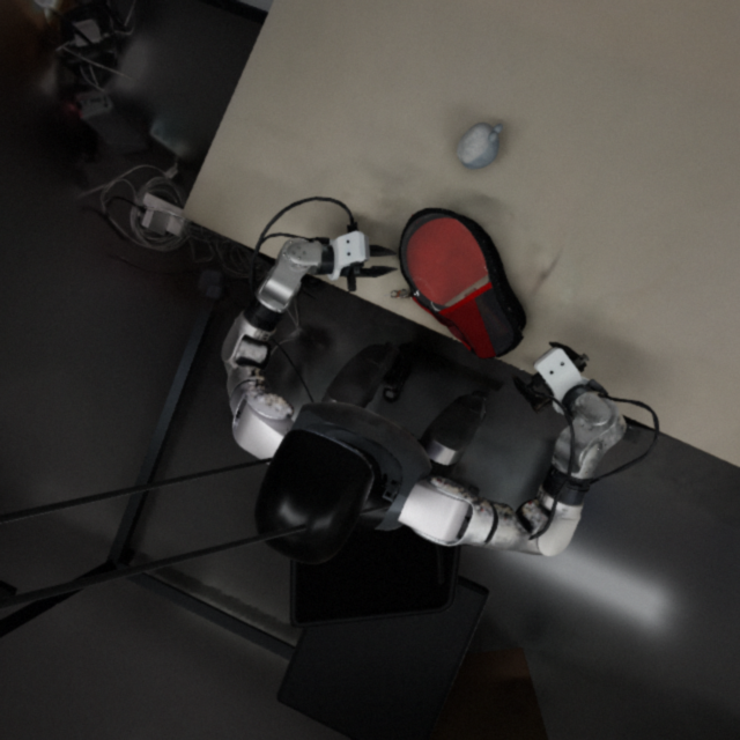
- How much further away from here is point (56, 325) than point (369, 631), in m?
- It's 0.6 meters deeper.
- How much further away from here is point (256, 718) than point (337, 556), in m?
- It's 0.5 meters deeper.
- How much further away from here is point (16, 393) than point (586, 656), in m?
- It's 0.3 meters deeper.
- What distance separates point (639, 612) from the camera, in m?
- Maybe 1.7 meters.
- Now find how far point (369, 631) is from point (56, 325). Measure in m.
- Close to 1.6 meters.
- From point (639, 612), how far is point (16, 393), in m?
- It's about 2.3 meters.
